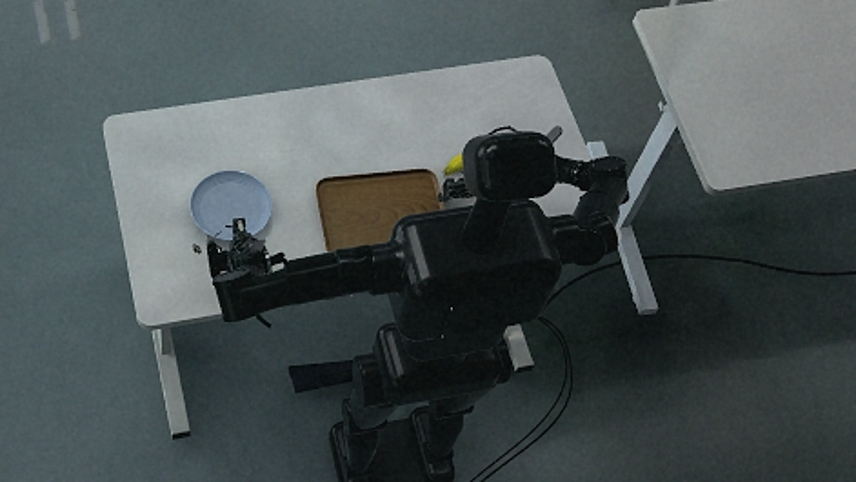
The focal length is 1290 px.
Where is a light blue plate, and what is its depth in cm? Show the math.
Pixel: (220, 199)
Endpoints: (189, 205), (272, 205)
Apparent size = 272 - 189 = 83 px
Actual size ≈ 20.0 cm
Depth = focal length · actual size / apparent size = 1290 · 20.0 / 83 = 310.8 cm
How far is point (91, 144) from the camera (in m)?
4.069
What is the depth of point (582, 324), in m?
3.880
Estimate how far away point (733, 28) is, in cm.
357.4
